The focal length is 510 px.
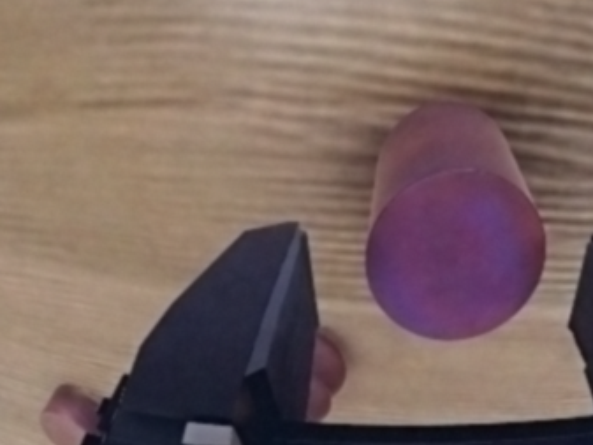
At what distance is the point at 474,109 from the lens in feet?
0.372

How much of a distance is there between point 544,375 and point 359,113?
11.4 centimetres

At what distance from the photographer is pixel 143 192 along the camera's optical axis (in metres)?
0.149

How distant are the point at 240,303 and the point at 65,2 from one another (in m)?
0.105

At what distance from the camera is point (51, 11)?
0.125 meters

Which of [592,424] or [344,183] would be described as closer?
[592,424]

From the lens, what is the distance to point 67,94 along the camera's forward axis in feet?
0.451

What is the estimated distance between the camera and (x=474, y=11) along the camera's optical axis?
0.343ft

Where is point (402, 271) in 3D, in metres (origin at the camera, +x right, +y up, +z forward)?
(0.020, -0.010, 0.098)

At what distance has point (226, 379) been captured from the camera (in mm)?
58

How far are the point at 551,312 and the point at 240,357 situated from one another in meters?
0.120

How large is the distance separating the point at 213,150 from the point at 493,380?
0.395ft

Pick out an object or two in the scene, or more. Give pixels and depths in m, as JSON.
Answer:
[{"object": "tall red cylinder", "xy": [481, 264], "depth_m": 0.093}]

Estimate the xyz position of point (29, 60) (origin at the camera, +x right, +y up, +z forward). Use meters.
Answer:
(-0.082, 0.045, 0.134)

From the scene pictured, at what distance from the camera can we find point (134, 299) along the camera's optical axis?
0.174 meters

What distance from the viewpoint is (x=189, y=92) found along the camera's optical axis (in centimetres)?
13.0
